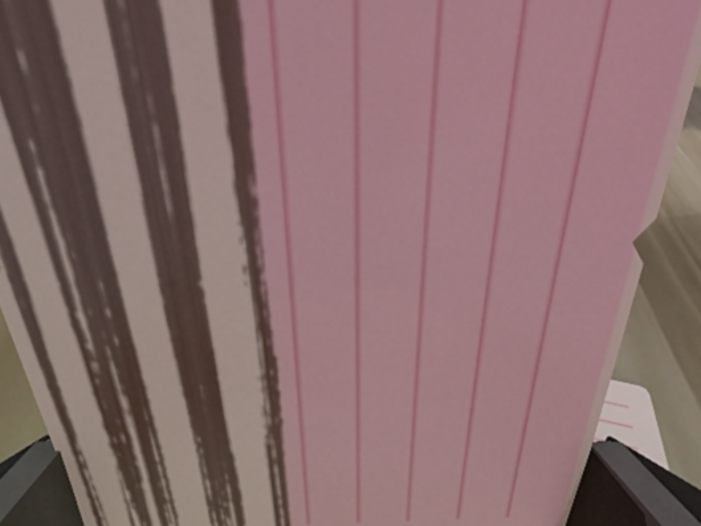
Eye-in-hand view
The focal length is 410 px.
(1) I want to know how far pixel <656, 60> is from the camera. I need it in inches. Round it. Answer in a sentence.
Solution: The depth is 2 in.
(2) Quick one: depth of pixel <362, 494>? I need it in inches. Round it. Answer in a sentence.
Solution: The depth is 3 in.
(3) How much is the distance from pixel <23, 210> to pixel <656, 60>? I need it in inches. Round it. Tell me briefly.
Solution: Estimated: 3 in.
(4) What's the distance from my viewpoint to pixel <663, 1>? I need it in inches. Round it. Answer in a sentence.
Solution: It's 2 in away.
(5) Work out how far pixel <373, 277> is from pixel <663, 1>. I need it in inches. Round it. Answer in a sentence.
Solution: That's roughly 2 in.
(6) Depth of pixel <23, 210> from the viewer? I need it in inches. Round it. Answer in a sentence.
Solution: The camera is 2 in from pixel <23, 210>.
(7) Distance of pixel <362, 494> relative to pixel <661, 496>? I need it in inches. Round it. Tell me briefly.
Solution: 2 in or so.
